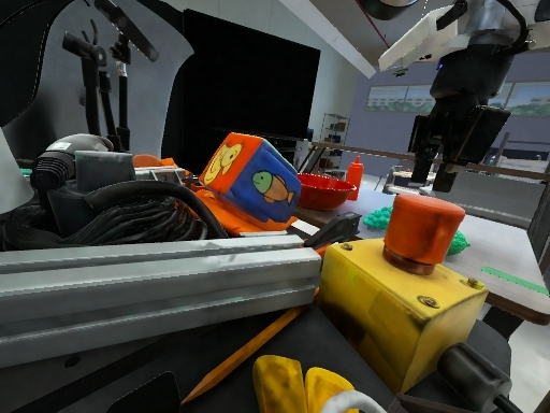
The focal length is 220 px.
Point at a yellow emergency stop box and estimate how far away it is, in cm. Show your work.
Location: (362, 290)
Edge pixels: (341, 334), (488, 290)
Apparent span = √((488 − 341)² + (334 − 290)²) = 153 px
True span ≈ 9.2 cm
Depth = focal length × true span ÷ apparent span = 220 × 9.2 ÷ 153 = 13.2 cm
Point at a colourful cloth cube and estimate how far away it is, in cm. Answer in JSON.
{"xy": [257, 193], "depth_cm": 24.1}
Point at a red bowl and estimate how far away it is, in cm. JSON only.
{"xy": [317, 189], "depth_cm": 40.3}
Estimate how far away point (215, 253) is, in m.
0.152
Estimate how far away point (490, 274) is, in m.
0.282
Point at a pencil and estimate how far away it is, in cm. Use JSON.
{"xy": [221, 369], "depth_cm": 11.6}
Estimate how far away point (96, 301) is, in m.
0.104
